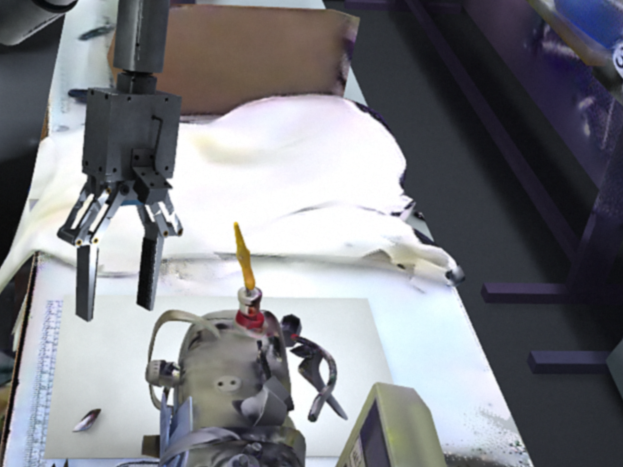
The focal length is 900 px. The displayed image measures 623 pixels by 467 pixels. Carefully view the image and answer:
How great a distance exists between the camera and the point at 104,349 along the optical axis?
1.001 m

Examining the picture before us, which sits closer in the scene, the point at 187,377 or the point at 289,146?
the point at 187,377

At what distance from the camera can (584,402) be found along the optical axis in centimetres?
216.3

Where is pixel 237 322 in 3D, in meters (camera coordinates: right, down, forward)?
(-0.059, 0.070, 0.706)

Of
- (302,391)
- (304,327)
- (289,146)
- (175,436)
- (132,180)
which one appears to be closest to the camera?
(175,436)

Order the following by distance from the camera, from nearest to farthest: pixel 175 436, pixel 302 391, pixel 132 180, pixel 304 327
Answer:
pixel 175 436, pixel 132 180, pixel 302 391, pixel 304 327

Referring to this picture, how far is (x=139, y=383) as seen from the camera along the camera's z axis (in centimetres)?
96.6

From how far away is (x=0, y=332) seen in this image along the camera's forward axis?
6.852 feet

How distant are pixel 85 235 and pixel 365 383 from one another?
0.373 meters

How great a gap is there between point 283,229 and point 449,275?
225 mm

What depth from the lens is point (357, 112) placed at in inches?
56.96

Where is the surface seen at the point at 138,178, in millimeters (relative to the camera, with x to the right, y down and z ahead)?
(-161, -51, 825)

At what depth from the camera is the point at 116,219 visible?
1169mm

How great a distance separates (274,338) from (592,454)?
1.519 metres

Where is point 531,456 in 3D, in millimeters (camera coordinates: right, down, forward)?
(477, 487, 1995)

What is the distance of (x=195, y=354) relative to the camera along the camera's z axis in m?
0.683

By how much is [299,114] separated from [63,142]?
1.228 ft

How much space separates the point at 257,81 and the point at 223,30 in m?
0.104

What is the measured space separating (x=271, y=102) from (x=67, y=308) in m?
0.571

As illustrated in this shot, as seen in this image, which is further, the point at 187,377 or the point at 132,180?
the point at 132,180

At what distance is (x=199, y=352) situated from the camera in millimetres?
685

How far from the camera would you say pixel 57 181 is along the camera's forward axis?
125.2 cm

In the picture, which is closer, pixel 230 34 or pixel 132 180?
pixel 132 180
